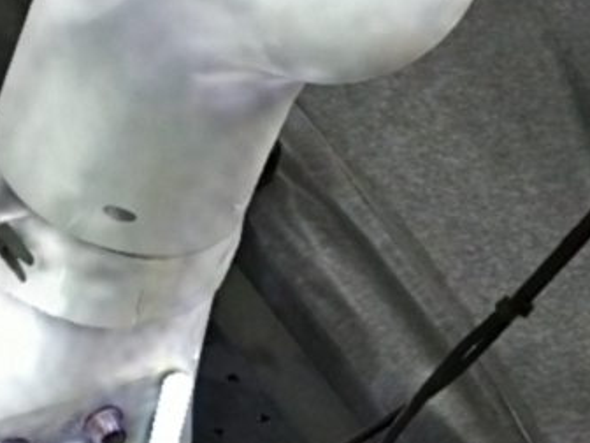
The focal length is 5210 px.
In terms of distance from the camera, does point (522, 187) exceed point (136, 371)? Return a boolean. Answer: True
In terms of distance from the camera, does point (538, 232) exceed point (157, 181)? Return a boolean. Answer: True
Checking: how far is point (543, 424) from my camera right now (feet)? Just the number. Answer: 7.8
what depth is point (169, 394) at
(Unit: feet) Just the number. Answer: 7.0
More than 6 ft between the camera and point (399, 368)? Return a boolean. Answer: True
